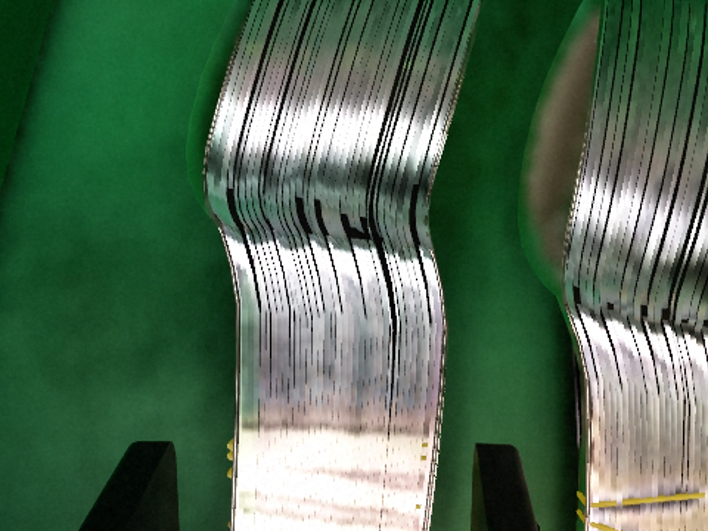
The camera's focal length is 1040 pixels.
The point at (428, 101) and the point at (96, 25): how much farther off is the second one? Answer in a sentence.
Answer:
Measured from the camera, the point at (96, 25) sits behind the point at (428, 101) by 4.5 cm.
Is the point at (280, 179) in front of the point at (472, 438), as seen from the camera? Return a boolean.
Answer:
true
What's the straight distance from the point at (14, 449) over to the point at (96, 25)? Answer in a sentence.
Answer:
The point at (96, 25) lies at a distance from the point at (14, 449) of about 9.3 cm.
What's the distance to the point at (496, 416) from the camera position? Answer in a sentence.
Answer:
From the viewpoint of this photo, the point at (496, 416) is 22.2 cm away.
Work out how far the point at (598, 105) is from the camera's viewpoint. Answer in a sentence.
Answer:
In camera coordinates, the point at (598, 105) has a depth of 18.0 cm.
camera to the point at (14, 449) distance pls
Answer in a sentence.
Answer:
The camera is separated from the point at (14, 449) by 22.7 cm.
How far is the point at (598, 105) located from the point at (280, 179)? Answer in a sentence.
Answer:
The vector from the point at (598, 105) to the point at (280, 179) has a length of 5.7 cm.
